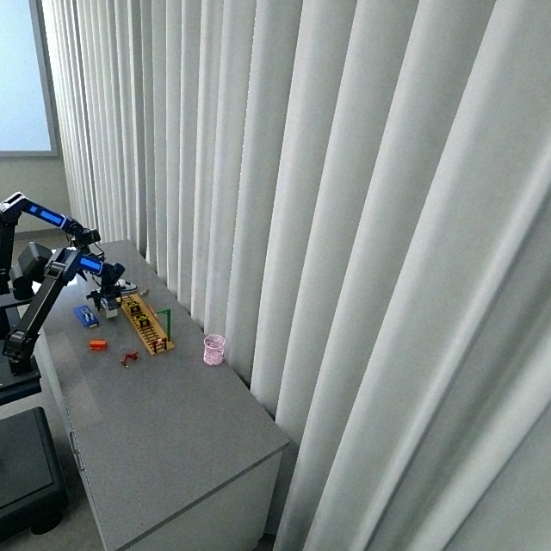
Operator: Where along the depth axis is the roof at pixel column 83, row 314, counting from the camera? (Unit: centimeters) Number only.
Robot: 170
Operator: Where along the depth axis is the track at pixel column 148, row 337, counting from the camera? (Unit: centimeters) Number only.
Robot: 166
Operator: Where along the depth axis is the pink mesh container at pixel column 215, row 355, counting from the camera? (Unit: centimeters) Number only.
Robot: 155
